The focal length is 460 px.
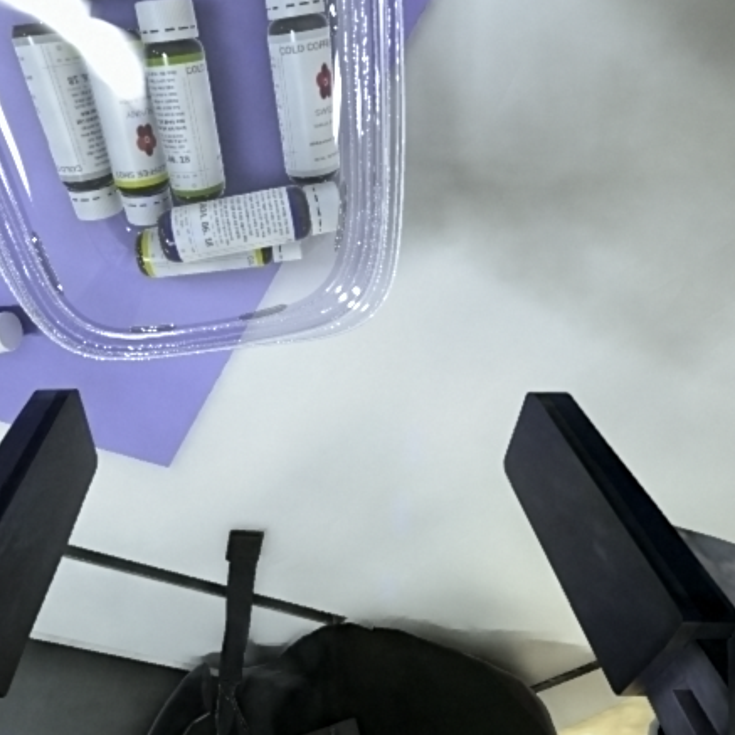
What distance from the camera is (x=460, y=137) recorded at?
0.703 ft

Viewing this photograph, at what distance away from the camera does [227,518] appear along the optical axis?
0.380 m

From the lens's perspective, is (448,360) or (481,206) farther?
(448,360)

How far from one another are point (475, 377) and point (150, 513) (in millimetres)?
262

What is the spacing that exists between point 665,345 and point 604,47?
192 millimetres

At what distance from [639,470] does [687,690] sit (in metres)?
0.376

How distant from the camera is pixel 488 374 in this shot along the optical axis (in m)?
0.322

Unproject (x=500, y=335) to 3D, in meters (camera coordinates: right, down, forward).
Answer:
(0.075, -0.026, 0.302)

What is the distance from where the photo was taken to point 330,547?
0.426 m

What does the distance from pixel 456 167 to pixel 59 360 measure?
248 millimetres

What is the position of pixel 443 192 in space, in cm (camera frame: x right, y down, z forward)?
(3.5, -9.1, 23.2)

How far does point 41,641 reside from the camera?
0.473 metres

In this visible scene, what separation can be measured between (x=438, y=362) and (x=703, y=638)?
24.1 cm

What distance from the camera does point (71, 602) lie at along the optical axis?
426 mm

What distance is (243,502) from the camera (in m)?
0.369

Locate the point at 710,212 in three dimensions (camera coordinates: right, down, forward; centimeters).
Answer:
(17.4, -8.7, 27.0)

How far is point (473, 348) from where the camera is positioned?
1.002 ft

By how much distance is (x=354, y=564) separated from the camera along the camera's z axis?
0.447m

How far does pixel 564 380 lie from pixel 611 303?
60 mm
